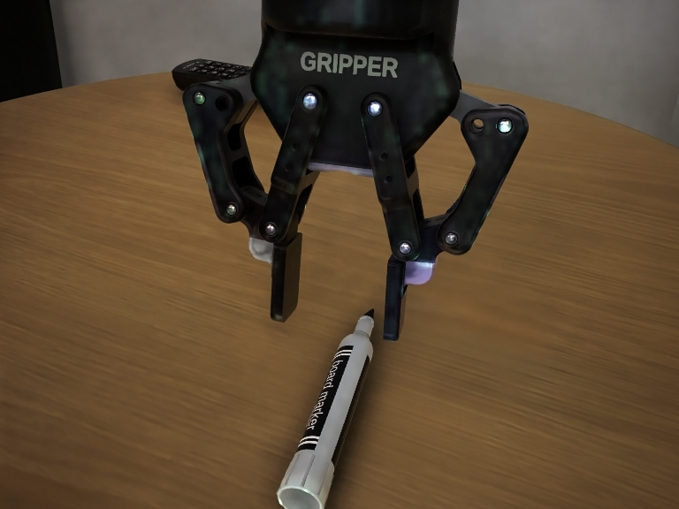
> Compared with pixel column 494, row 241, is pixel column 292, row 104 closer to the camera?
yes
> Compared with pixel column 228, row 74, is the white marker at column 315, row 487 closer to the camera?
yes
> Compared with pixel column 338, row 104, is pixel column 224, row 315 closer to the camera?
no
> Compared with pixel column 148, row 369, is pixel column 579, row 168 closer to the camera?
no
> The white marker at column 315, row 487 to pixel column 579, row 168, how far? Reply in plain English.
That's roughly 14.4 inches.
